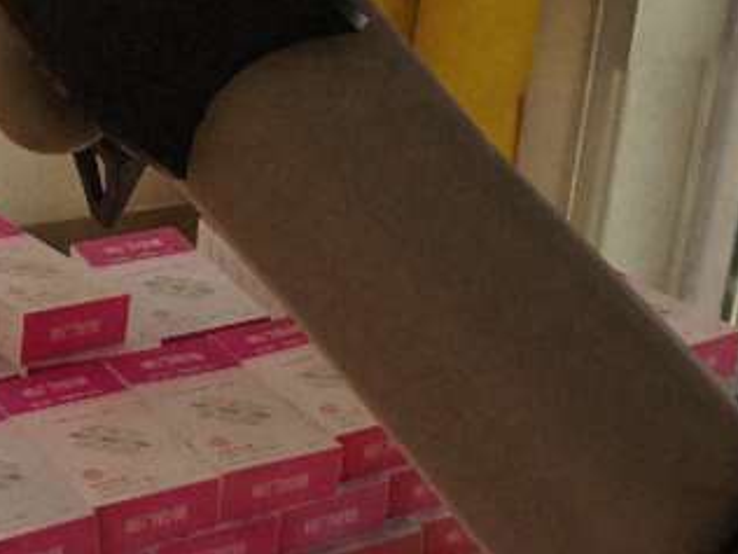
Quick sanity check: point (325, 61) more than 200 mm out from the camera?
Yes
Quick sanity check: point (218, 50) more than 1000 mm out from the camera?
No
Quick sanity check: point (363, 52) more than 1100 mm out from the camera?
No
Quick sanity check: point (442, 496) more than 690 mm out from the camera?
No
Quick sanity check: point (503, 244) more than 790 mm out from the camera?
No
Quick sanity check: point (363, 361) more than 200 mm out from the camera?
Yes
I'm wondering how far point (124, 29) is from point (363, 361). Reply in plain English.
They're about 102 mm apart.
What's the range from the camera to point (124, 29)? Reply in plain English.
That's 421 mm.
